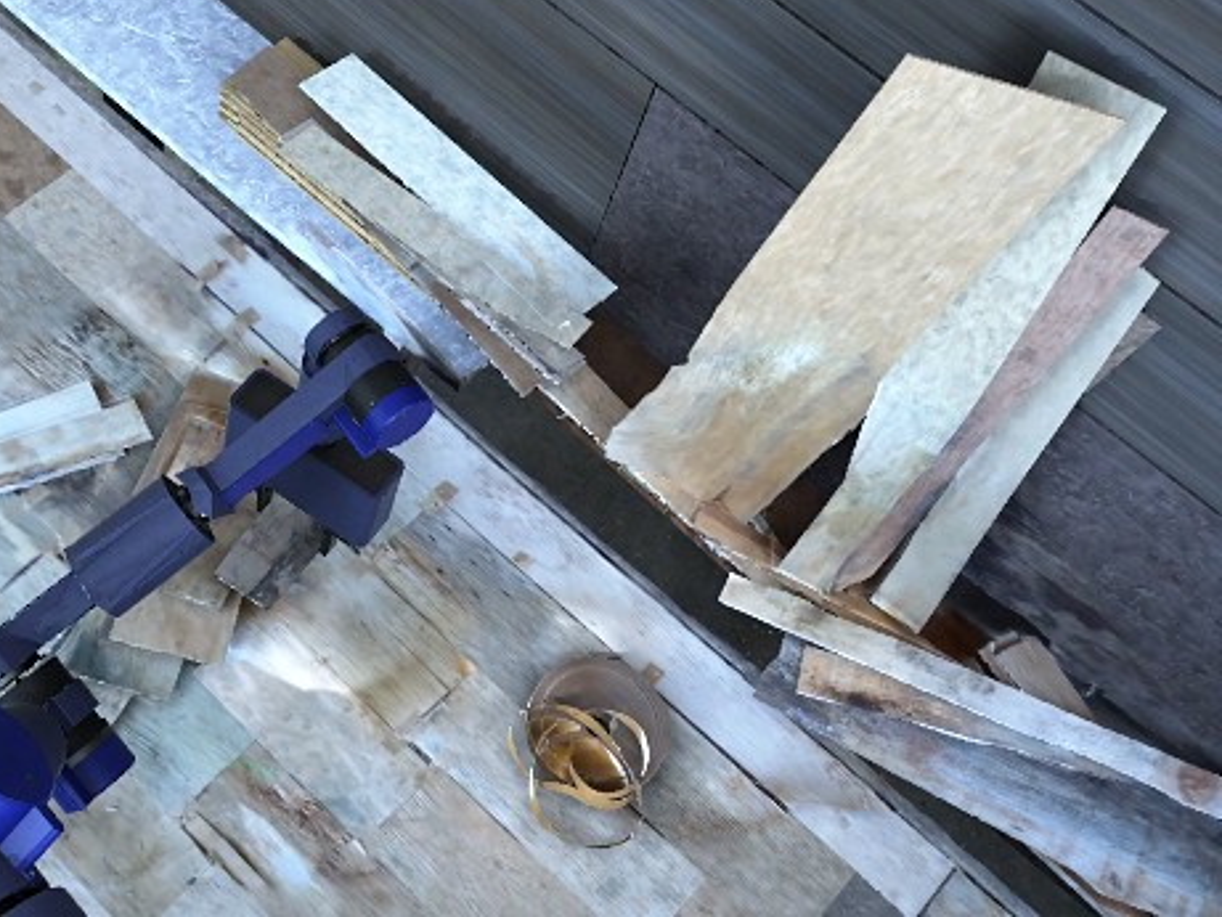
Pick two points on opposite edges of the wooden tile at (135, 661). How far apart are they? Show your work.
Physical size ≈ 9.2 cm
Opposite edges: (80, 638), (177, 679)
Size in the image = √((177 - 80)² + (679 - 638)²) = 105 px
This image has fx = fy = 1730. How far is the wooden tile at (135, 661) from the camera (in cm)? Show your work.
Distance = focal length × physical size / size in the image = 1730 × 9.2 / 105 = 151.6 cm
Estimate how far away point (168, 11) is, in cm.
181.4
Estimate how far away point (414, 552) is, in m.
1.587
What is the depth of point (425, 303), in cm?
167.1
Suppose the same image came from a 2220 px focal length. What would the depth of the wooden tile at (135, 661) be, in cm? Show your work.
Distance = focal length × physical size / size in the image = 2220 × 9.2 / 105 = 194.5 cm
